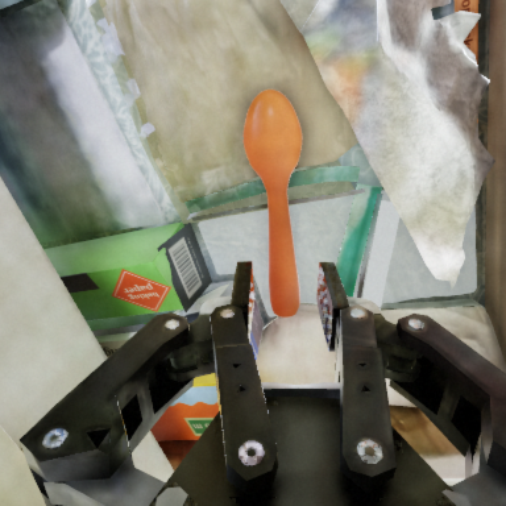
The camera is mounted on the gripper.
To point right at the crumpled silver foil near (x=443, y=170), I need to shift 84mm right and 40mm up.
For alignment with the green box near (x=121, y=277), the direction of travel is left.
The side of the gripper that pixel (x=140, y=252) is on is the left.
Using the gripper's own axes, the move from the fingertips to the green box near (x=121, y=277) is 94mm left, 23mm down and 41mm forward.
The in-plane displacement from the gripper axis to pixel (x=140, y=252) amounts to 85mm left and 13mm down.
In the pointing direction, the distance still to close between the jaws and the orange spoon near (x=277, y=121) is 63mm.
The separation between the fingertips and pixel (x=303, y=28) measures 126mm.
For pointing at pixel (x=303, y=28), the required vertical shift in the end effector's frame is up.
